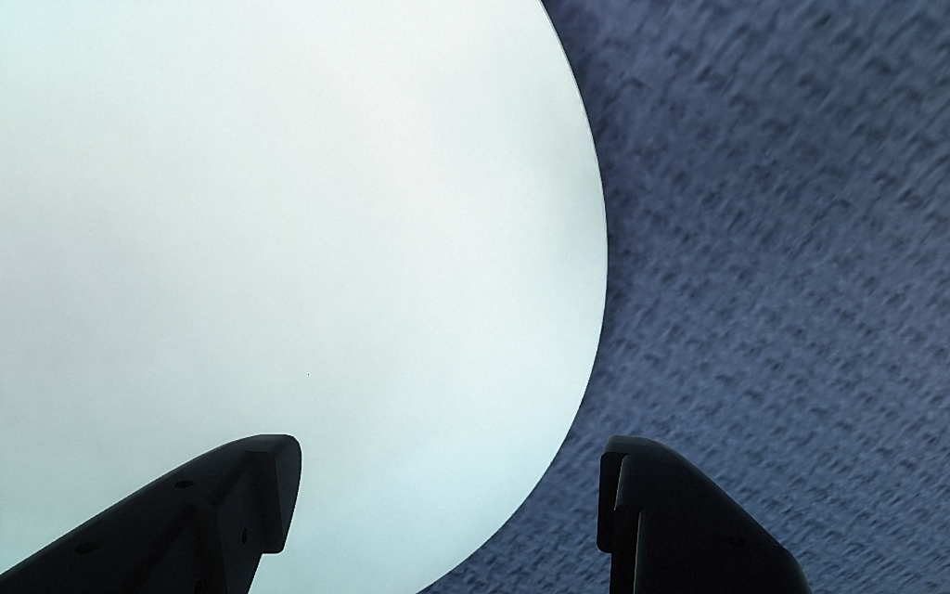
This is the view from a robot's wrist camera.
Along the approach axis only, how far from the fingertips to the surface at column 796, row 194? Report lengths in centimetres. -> Approximately 9.8 centimetres.
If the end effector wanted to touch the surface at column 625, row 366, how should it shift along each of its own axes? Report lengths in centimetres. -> Measured from the fingertips in the gripper frame, the surface at column 625, row 366 lies 4.6 centimetres to the right, 3.7 centimetres down and 10.7 centimetres forward.
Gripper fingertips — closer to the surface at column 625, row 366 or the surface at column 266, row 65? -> My pick is the surface at column 266, row 65.
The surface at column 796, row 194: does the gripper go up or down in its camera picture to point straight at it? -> It has to go up to point at the surface at column 796, row 194.
